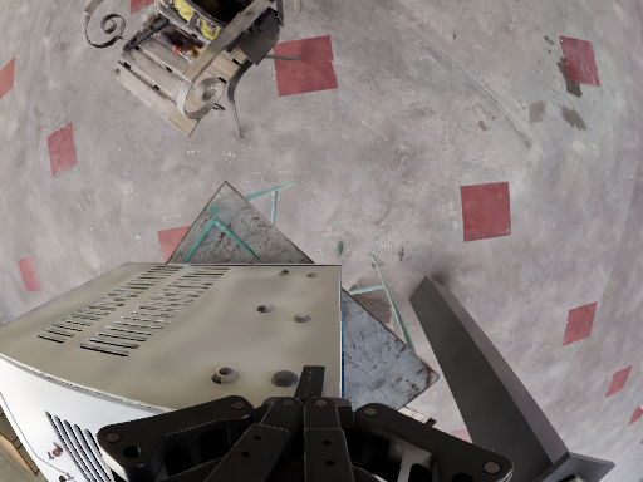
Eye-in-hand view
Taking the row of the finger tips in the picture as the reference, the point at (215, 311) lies above it.
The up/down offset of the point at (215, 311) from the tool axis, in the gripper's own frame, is 7 mm up.
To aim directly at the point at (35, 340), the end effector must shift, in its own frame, down.
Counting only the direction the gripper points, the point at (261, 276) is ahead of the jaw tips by 211 mm.
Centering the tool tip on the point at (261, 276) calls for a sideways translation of 83 mm left.
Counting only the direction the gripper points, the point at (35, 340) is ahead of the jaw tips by 10 mm.
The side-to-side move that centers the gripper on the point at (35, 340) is 242 mm left.
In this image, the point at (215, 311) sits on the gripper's left.
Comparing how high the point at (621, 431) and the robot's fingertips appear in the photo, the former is lower.
